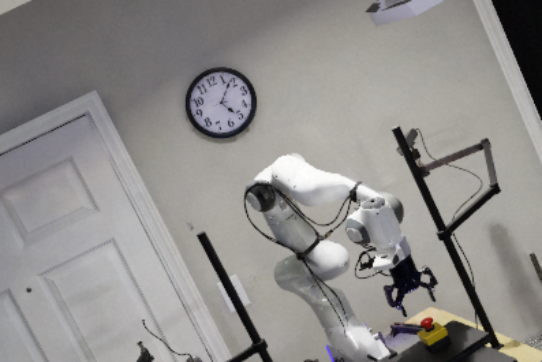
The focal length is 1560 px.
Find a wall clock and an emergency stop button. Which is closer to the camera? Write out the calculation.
Wall clock: pixel (210, 114), depth ≈ 543.4 cm
Emergency stop button: pixel (432, 339), depth ≈ 442.1 cm
Compare the depths: 442.1 < 543.4
Closer to the camera: emergency stop button
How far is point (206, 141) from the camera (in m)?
5.47
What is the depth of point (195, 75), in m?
5.41
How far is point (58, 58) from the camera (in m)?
5.29
